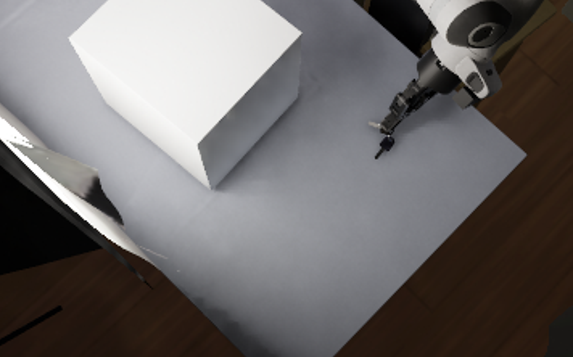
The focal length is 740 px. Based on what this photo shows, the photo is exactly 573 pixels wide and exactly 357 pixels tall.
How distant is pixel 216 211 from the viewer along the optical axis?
127.5cm

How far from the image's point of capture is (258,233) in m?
1.265

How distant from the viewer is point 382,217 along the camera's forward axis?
4.187ft

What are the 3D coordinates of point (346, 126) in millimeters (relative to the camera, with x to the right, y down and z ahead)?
(108, -93, 1322)

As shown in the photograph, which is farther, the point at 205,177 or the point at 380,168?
the point at 380,168

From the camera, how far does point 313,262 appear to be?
125.2 centimetres

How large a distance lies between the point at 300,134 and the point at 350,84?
13.3cm

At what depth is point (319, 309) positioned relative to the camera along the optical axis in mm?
1231

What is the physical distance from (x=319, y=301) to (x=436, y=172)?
30.9 centimetres

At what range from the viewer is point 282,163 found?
4.269 feet

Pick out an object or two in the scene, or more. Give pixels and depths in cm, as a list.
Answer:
- white cabinet (171, 47): 108.6 cm

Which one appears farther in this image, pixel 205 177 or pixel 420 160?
pixel 420 160

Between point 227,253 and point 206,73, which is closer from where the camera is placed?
point 206,73

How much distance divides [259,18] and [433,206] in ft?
1.475

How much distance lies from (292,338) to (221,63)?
1.519 ft

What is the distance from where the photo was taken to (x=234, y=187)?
128.8cm

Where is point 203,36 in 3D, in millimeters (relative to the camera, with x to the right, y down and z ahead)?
(-121, -208, 1092)

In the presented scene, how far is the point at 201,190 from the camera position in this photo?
1.285 m
